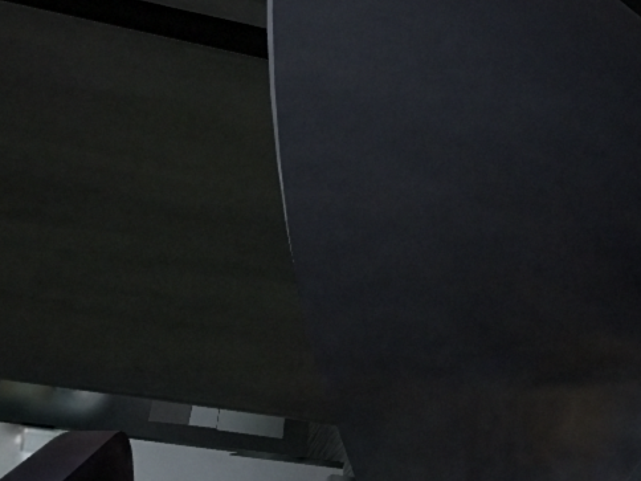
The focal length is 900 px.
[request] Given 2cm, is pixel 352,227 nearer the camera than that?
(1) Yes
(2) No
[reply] (2)
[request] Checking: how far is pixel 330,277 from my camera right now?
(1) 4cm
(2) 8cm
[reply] (1)
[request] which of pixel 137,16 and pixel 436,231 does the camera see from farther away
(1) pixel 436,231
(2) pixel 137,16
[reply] (2)
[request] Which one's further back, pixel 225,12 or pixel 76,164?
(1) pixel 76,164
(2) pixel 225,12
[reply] (1)
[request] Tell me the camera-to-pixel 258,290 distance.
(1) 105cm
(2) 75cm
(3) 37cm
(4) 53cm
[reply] (2)
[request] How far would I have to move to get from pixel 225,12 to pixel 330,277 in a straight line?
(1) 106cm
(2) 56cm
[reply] (2)
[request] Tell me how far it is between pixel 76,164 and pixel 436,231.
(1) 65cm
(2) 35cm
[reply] (1)
